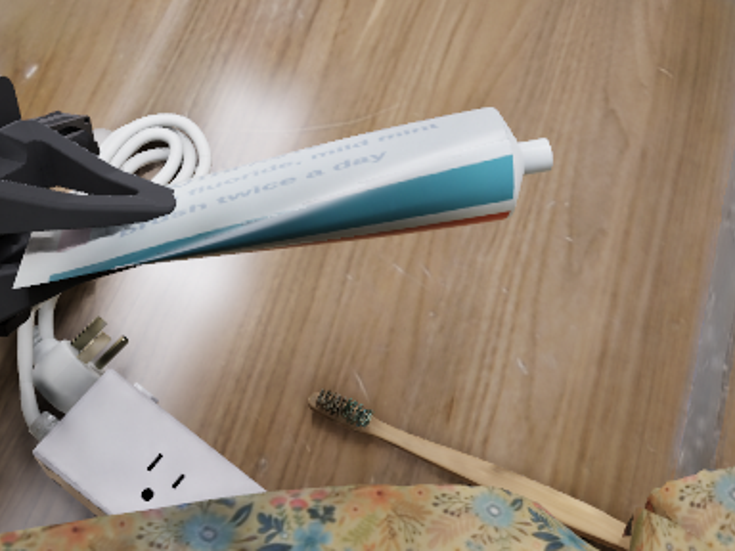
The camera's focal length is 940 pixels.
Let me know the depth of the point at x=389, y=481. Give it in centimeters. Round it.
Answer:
About 46 cm from the camera.
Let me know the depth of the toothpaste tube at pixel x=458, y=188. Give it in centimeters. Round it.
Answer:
About 29 cm from the camera.
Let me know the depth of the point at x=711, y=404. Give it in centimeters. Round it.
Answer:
About 52 cm from the camera.
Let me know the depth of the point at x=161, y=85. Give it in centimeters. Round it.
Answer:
About 52 cm from the camera.
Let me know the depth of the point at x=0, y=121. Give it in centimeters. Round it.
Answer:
About 33 cm from the camera.
